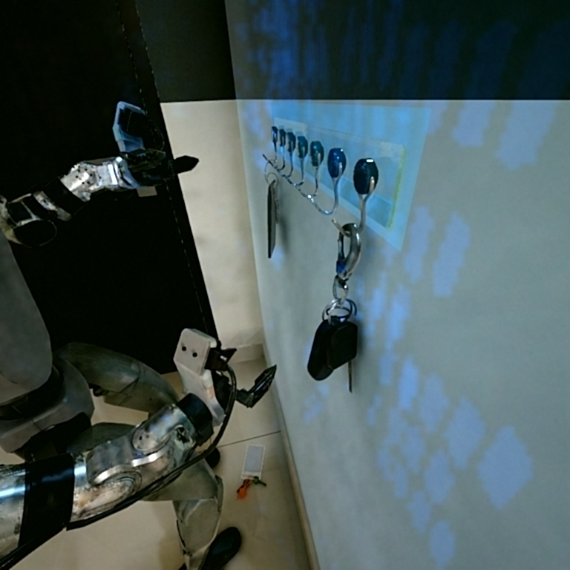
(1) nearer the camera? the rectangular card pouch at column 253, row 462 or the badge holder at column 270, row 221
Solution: the badge holder
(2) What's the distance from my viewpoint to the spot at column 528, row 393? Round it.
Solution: 9 centimetres
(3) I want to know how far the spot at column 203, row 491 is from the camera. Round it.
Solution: 60 centimetres
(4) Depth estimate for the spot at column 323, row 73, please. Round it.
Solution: 20 centimetres
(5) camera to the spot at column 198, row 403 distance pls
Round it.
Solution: 35 centimetres
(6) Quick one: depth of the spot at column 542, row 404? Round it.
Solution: 9 centimetres
